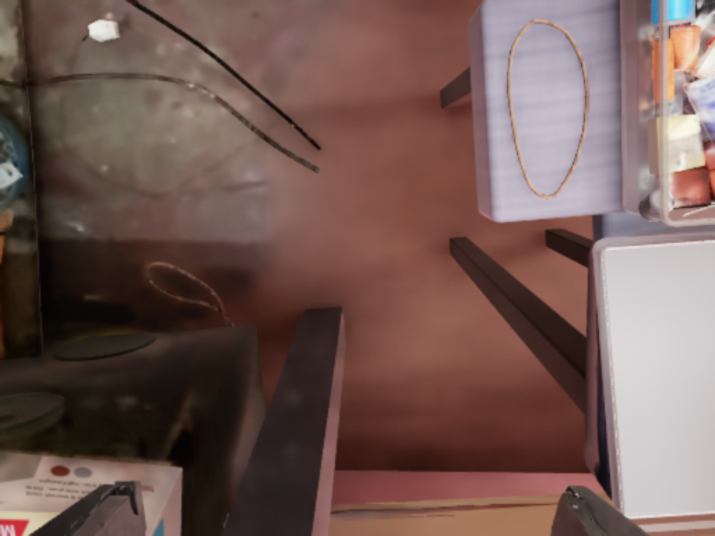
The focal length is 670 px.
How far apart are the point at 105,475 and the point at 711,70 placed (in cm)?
48.1

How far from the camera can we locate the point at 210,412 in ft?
2.271

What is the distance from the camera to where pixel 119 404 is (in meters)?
0.698

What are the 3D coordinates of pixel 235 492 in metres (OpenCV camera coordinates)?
(-0.140, 0.257, 0.773)

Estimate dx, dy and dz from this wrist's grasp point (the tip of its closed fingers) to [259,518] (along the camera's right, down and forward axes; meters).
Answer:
(-0.060, 0.123, 0.332)

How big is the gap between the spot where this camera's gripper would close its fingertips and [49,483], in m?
0.485

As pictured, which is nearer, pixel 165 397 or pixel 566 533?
pixel 566 533

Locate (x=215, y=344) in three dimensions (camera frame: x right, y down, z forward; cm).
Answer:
(-18.9, 10.1, 90.0)

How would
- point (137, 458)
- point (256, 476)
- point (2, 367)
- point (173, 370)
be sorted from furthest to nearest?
point (2, 367)
point (173, 370)
point (137, 458)
point (256, 476)

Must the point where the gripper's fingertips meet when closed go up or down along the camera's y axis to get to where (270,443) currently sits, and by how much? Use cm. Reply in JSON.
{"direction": "down", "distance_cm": 10.4}

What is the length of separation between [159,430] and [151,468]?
0.301ft

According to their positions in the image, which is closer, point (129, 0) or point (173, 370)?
point (129, 0)

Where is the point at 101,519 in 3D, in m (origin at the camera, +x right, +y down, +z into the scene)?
(-0.031, 0.030, 0.080)

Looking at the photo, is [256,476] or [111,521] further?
[256,476]

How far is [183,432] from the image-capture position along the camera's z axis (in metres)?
0.609

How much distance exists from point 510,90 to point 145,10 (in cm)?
48.8

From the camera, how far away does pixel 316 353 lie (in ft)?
2.512

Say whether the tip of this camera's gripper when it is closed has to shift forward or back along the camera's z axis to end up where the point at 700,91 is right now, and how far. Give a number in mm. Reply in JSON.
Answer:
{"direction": "forward", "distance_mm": 143}

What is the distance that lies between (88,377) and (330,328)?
0.973ft

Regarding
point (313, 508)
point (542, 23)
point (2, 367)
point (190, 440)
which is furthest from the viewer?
point (2, 367)

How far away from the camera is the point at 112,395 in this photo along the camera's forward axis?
2.383 ft

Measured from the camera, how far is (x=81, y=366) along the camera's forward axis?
2.786 feet

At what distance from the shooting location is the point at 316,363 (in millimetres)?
730

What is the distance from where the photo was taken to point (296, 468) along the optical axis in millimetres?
489

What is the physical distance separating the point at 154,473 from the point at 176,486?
2.0 cm

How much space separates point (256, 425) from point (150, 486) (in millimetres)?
424

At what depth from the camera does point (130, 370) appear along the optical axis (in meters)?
0.813
